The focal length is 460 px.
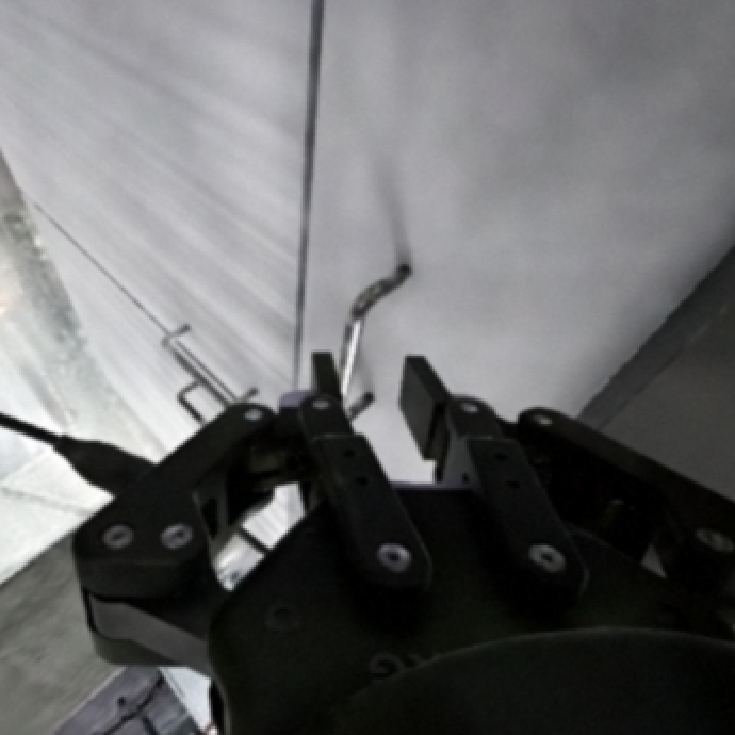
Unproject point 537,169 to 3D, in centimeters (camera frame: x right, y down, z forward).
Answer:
(5.0, -6.1, 15.0)

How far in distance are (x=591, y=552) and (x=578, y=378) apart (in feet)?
0.333

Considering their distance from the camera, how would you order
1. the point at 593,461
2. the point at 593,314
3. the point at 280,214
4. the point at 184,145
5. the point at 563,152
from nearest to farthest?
the point at 593,461 < the point at 563,152 < the point at 593,314 < the point at 280,214 < the point at 184,145

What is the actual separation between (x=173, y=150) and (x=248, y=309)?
0.111 meters

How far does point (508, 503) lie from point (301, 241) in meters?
0.187

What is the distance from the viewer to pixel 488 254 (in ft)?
0.580

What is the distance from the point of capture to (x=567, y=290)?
0.166 meters

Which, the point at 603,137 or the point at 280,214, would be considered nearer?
the point at 603,137

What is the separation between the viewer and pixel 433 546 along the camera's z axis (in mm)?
87

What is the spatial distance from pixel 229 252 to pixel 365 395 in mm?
130

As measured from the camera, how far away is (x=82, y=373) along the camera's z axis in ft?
3.266

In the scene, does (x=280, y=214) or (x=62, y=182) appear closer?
(x=280, y=214)

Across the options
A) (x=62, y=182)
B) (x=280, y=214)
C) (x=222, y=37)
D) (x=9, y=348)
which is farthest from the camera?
(x=9, y=348)

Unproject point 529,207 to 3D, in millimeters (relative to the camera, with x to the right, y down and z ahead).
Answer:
(50, -52, 158)

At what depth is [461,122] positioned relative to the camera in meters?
0.156

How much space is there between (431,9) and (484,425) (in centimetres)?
12.4

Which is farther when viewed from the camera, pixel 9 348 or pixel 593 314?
pixel 9 348

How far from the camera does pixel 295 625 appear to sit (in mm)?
68

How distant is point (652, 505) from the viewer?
0.108 m

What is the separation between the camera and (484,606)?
7.7 cm

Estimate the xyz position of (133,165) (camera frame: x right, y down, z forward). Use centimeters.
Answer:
(-17.4, -15.0, 31.9)

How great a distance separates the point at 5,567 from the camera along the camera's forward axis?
1.175 meters

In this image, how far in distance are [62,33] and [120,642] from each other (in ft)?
1.248
